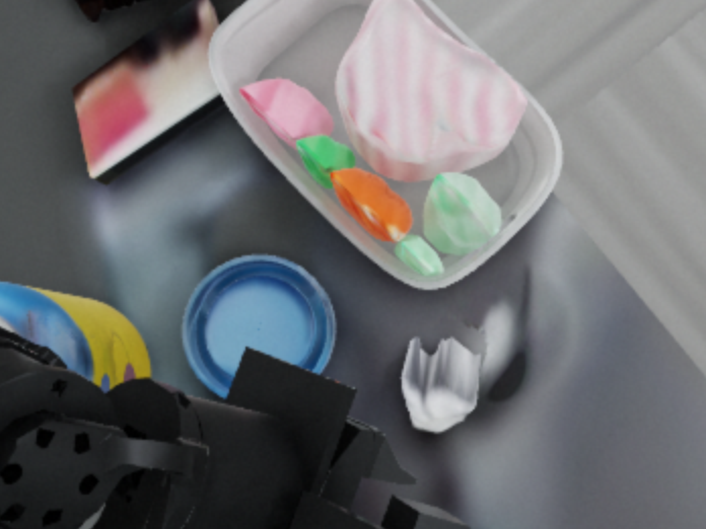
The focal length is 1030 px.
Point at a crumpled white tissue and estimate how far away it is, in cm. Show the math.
Position in the image: (435, 402)
Edges: (435, 433), (444, 338)
Size in the image = √((444 - 435)² + (433 - 338)²) = 95 px
Actual size ≈ 6.0 cm
Distance from the camera = focal length × actual size / size in the image = 1030 × 6.0 / 95 = 65.1 cm
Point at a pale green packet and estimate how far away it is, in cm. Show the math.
Position in the image: (459, 201)
Edges: (424, 213), (501, 213)
Size in the image = 501 - 424 = 77 px
Actual size ≈ 4.6 cm
Distance from the camera = focal length × actual size / size in the image = 1030 × 4.6 / 77 = 61.5 cm
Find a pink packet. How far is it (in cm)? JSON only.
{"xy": [299, 112], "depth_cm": 61.1}
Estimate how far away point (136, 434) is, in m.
0.39
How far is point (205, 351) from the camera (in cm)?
64.9
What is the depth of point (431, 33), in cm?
60.8
